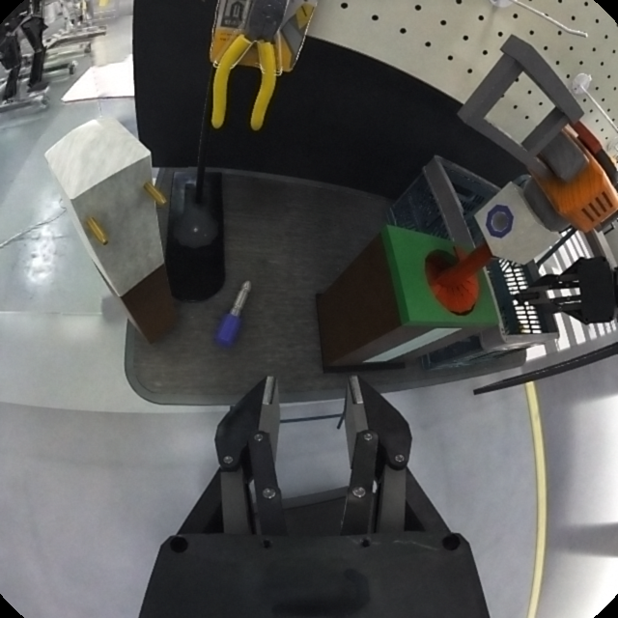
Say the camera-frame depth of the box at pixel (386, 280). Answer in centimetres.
~23 centimetres
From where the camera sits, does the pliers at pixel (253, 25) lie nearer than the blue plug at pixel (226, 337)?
yep
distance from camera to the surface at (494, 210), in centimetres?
~16 centimetres
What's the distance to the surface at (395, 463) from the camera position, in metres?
~0.09 metres
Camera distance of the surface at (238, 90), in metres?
~0.29 metres
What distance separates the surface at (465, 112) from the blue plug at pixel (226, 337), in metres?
~0.29 metres
